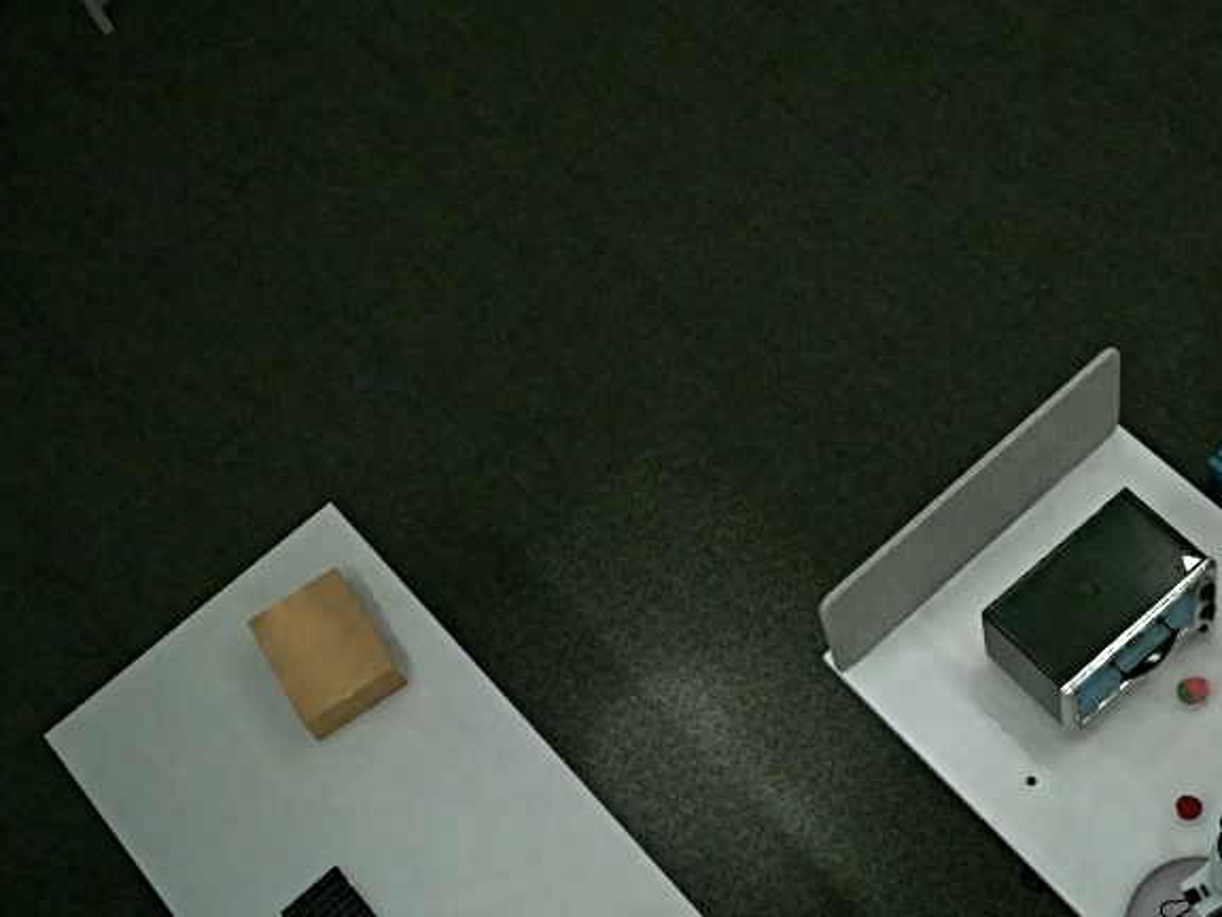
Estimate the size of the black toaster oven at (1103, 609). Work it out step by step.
Physical size: about 40.7 cm
Opposite edges: (1018, 684), (1185, 539)
Size in pixels = sqrt((1185 - 1018)^2 + (684 - 539)^2) = 221 px
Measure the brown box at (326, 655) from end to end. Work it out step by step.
Physical size: about 27.4 cm
Opposite edges: (290, 594), (361, 712)
Size in pixels = sqrt((361 - 290)^2 + (712 - 594)^2) = 138 px
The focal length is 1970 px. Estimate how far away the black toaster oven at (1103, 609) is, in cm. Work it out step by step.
Depth = focal length * physical size / size in pixels = 1970 * 40.7 / 221 = 362.8 cm
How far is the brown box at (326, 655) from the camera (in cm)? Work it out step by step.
Depth = focal length * physical size / size in pixels = 1970 * 27.4 / 138 = 391.1 cm
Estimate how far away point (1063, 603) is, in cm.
357.6
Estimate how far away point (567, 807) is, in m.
3.616
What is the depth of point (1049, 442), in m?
3.750
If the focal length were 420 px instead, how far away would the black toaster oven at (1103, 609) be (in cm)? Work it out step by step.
Depth = focal length * physical size / size in pixels = 420 * 40.7 / 221 = 77.3 cm
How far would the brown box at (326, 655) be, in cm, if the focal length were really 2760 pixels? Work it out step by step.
Depth = focal length * physical size / size in pixels = 2760 * 27.4 / 138 = 548.0 cm
